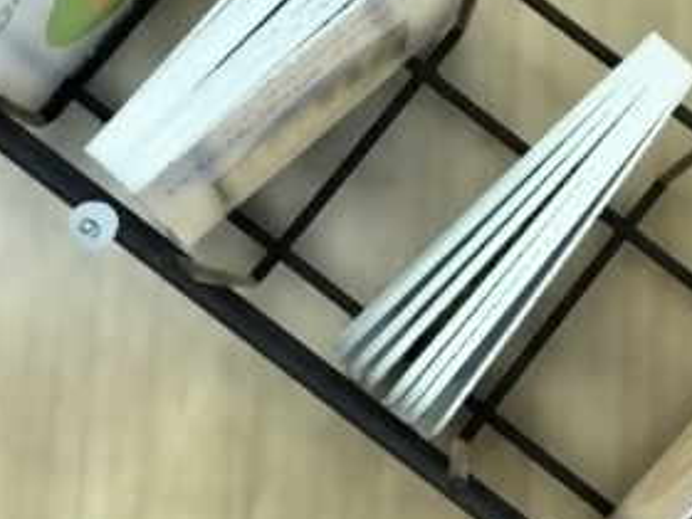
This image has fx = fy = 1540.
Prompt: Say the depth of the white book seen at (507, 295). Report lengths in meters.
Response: 0.293 m

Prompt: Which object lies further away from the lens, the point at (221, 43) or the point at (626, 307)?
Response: The point at (626, 307)

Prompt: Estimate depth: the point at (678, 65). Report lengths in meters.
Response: 0.297 m

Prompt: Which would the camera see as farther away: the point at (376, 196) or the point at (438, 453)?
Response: The point at (376, 196)

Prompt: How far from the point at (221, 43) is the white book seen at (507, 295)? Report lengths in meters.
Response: 0.074 m

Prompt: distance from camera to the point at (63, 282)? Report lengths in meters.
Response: 0.398 m

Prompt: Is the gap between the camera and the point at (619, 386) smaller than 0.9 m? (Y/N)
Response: Y

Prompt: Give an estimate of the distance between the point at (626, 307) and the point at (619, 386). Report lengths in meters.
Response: 0.021 m

